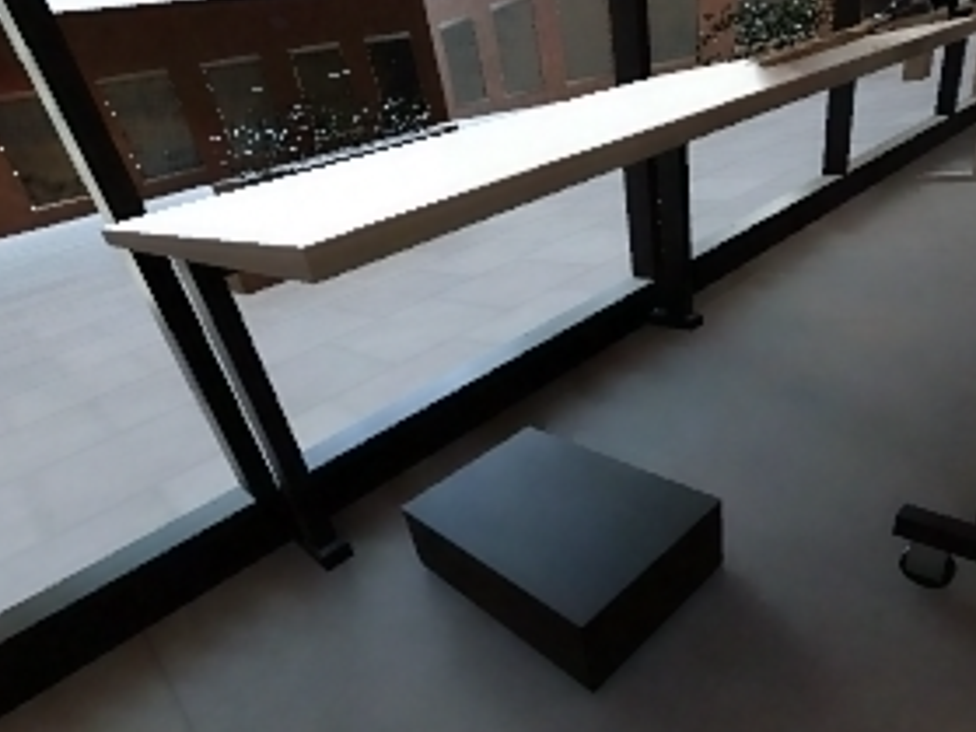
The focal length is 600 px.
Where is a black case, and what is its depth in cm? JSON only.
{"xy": [620, 572], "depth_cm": 93.3}
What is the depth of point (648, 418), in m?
1.598
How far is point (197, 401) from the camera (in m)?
1.297
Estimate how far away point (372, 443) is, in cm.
152.1
